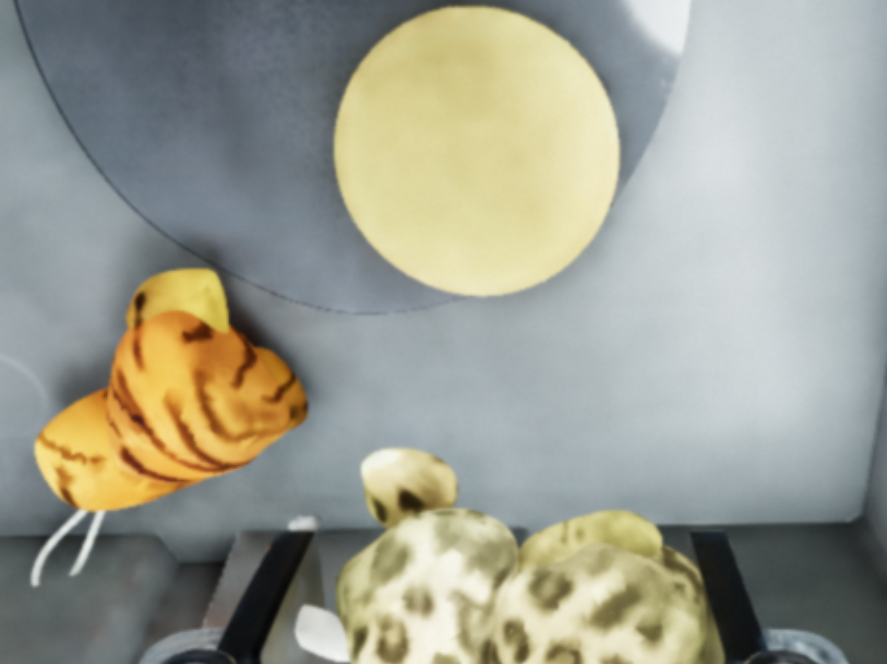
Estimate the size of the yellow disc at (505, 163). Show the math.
Real span ≈ 7.1 cm
Endpoints: (347, 85), (606, 214)
Span in pixels = √((606 − 347)² + (214 − 85)²) = 289 px
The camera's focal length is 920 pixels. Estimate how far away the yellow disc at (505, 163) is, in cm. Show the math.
Distance = focal length × real span ÷ span in pixels = 920 × 7.1 ÷ 289 = 22.6 cm
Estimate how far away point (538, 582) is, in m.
0.15
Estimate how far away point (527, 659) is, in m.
0.14
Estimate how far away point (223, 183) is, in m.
0.24
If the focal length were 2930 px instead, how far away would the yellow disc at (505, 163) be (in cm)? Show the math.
Distance = focal length × real span ÷ span in pixels = 2930 × 7.1 ÷ 289 = 72.0 cm
